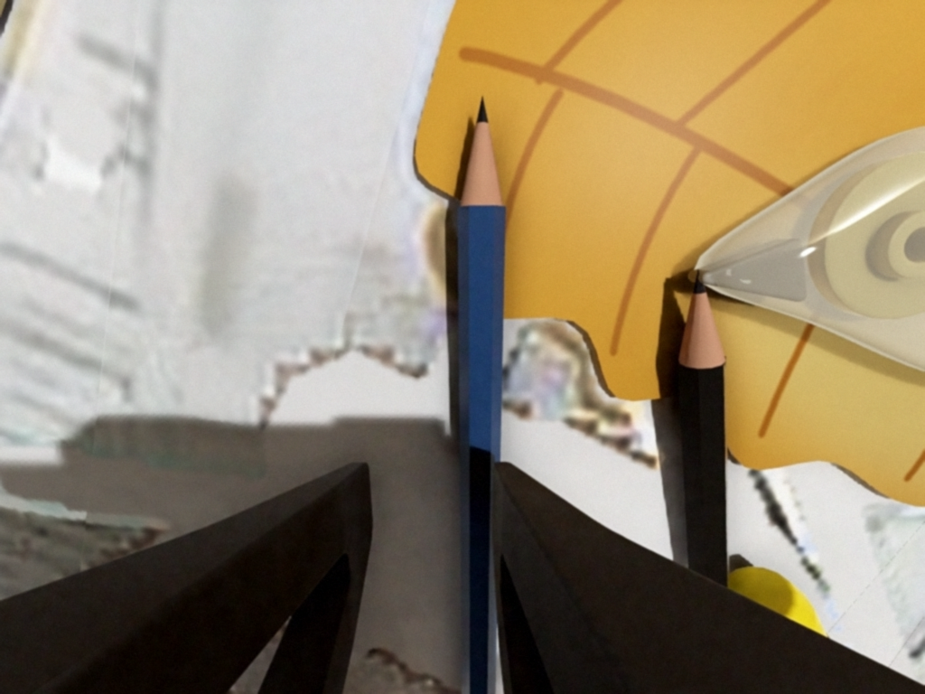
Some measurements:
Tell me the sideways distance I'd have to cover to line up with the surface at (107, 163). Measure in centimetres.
Best guess: 5.8 centimetres left.
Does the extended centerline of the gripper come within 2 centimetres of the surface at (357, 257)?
no
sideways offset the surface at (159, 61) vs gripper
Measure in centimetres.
4.5 centimetres left, roughly.
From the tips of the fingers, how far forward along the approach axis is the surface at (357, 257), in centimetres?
That'd be 1.6 centimetres.
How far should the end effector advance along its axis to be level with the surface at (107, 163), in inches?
0.7 inches in the pointing direction.
